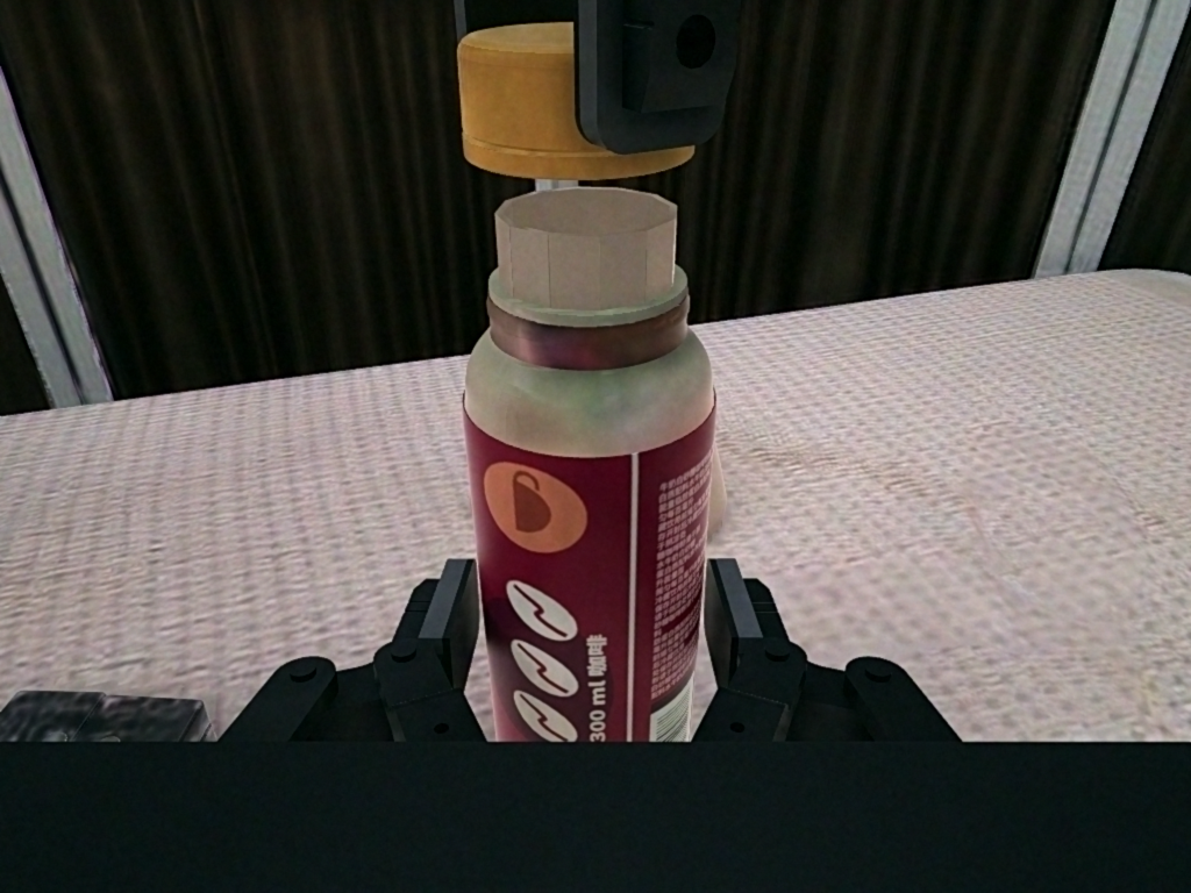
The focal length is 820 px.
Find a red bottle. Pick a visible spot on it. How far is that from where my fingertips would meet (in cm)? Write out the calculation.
Where the fingertips would meet: pixel (591, 595), depth: about 20.7 cm
Red bottle: pixel (606, 477), depth: about 15.3 cm
Ahead = object depth - fingertip depth = 15.3 - 20.7 = -5.4 cm
Right of the fingertips: about 0.3 cm
Down from the fingertips: about -3.2 cm
Total distance = sqrt(ahead^2 + right^2 + down^2) = sqrt((-5.4)^2 + 0.3^2 + (-3.2)^2) = 6.3 cm
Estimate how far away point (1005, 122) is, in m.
0.64
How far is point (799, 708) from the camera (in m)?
0.16
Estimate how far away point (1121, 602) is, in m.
0.31
